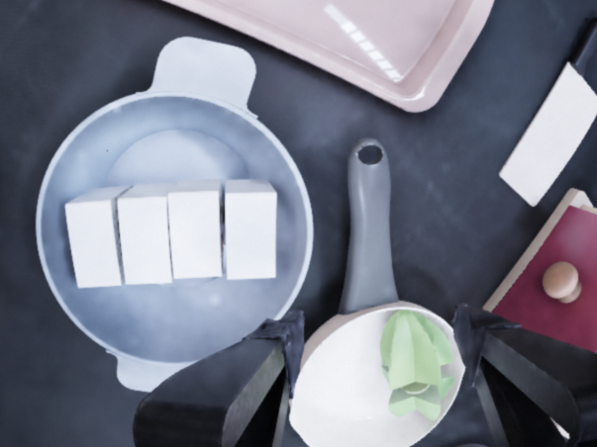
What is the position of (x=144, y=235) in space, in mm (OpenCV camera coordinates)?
(-63, 4, 162)

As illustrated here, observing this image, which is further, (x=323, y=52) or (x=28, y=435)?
(x=28, y=435)

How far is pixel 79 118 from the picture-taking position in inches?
7.53

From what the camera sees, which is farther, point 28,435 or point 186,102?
point 28,435

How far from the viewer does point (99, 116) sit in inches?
5.68

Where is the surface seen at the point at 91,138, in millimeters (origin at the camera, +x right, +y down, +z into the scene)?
(-91, -38, 165)

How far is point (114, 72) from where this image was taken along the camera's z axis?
0.190 m

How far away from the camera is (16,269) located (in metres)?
0.201

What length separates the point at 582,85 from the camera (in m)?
0.236

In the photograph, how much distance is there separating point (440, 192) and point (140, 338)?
7.40 inches

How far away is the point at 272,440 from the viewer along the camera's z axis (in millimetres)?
104

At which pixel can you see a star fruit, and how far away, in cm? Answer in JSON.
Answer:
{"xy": [422, 349], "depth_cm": 22.6}

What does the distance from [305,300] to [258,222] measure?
9.0 centimetres

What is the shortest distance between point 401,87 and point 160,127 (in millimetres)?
127

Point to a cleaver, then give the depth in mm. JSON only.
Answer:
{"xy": [543, 142], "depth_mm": 244}

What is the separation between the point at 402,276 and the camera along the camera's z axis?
253 millimetres

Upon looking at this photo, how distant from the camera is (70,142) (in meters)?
0.145

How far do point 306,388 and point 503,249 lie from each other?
0.543ft

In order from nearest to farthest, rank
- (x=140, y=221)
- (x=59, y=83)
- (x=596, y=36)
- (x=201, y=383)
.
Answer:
(x=201, y=383), (x=140, y=221), (x=59, y=83), (x=596, y=36)
